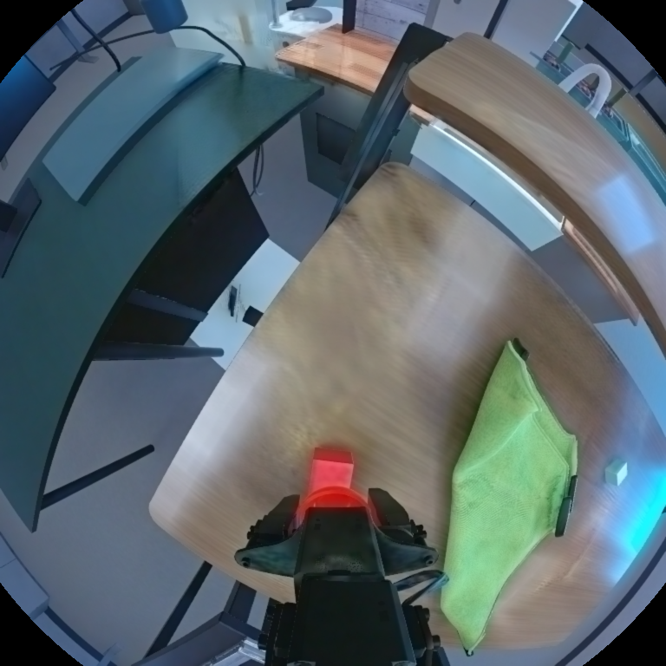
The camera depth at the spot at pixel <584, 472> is 8.4 inches.
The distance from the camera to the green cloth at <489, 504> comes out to 7.9 inches.
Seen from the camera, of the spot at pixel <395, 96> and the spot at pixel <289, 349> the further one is the spot at pixel <289, 349>.
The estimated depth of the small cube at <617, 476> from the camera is 7.5 inches.
